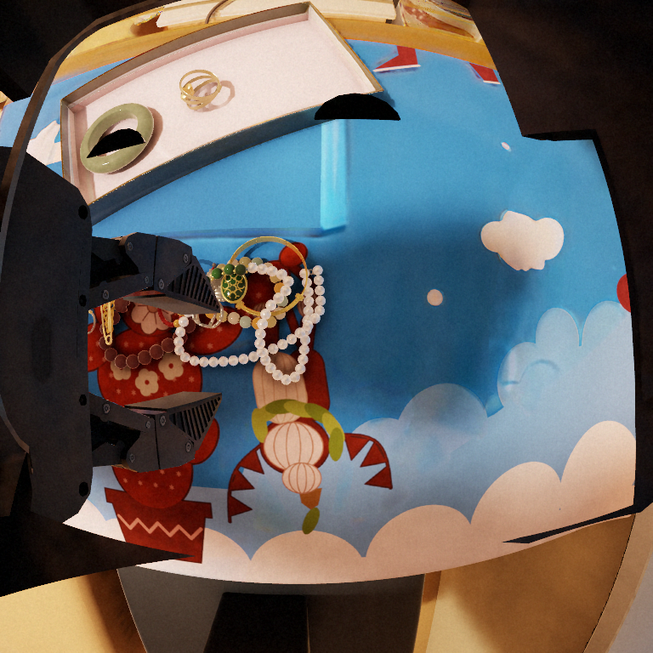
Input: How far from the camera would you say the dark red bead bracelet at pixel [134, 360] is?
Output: 234 mm
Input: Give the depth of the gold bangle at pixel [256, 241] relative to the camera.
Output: 248 mm
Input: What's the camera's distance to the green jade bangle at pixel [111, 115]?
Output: 245 mm
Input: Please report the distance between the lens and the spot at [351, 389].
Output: 253 mm
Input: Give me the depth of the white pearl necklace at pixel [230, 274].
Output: 229 mm
